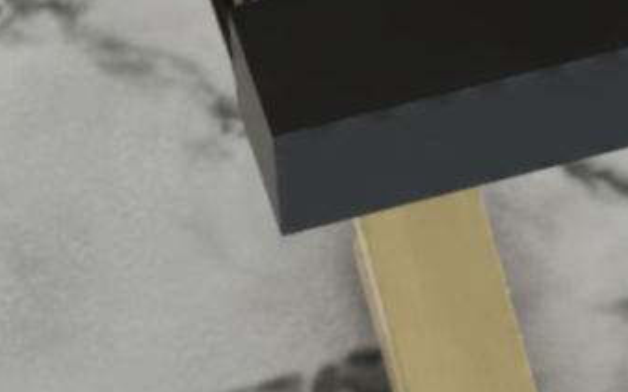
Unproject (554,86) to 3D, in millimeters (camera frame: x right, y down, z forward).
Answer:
(35, -16, 609)

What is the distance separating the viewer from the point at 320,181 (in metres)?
0.61

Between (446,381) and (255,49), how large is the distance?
8.78 inches

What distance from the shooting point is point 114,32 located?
88.0cm

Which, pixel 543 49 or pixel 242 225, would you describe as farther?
pixel 242 225

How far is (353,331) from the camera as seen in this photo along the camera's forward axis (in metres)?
0.86

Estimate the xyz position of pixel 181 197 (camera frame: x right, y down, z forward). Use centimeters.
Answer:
(-2.8, 0.0, 86.7)

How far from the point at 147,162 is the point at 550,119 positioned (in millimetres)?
264

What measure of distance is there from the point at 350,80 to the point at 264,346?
256 mm

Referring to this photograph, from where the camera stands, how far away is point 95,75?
34.51 inches

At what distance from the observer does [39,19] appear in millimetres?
881

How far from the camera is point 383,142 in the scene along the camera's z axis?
0.61 metres

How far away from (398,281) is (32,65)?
101 millimetres

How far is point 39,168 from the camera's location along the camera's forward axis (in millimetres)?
869

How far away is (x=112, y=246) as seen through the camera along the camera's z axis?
0.86m
